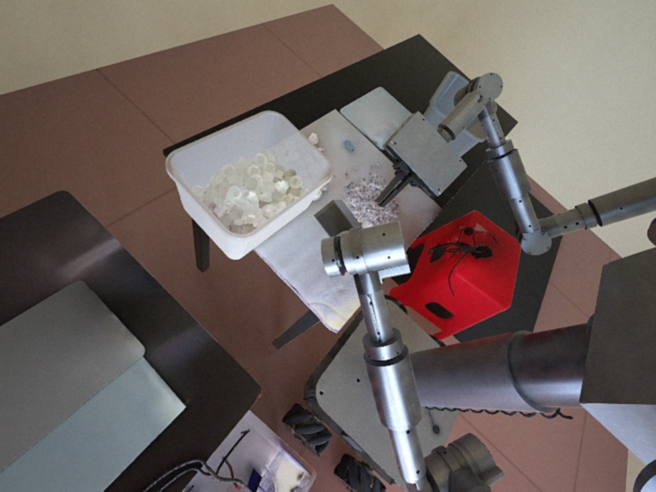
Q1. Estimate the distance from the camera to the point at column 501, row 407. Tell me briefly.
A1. I'd say 63.7 cm.

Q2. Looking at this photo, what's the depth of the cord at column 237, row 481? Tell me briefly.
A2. Close to 53.3 cm.

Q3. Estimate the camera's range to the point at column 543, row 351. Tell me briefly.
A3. Its depth is about 54.4 cm.

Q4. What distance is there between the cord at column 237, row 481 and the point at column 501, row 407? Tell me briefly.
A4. Close to 54.6 cm.

